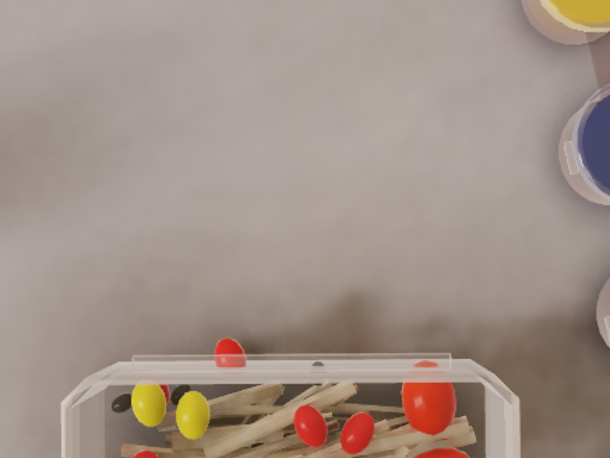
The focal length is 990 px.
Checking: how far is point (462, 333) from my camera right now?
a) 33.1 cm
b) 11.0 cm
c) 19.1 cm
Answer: c
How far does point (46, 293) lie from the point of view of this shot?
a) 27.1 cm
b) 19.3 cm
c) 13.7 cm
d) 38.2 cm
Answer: b
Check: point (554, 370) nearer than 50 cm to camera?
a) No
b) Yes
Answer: b
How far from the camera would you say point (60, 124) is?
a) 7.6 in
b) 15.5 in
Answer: a
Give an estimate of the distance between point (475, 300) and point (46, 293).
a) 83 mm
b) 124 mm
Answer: a
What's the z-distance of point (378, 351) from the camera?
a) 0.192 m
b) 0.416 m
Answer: a
